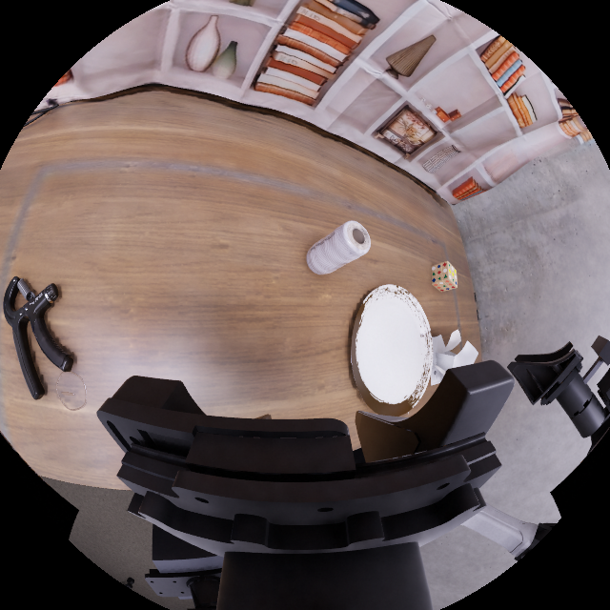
The straight-line distance between the black grip strengthener @ [52, 347] and the white thread spool @ [340, 243] is 38.0 centimeters.
The straight-line distance between point [112, 250] and the white plate @ [405, 352] is 53.4 centimeters.
The straight-line distance between point [129, 247] and point [542, 326] is 108.6 centimeters.
The straight-line distance between point [136, 307] and point [343, 213] is 39.0 centimeters.
The straight-line distance between point [252, 207] and point [417, 131] is 49.1 centimeters.
From where the picture was taken, the black grip strengthener @ [52, 347] is about 14.3 centimeters away.
Judging by eye, point [129, 247] is 23.0 centimeters from the camera.
Of the two, the white plate @ [405, 352] and the white thread spool @ [340, 243], the one nearest the camera is the white thread spool.
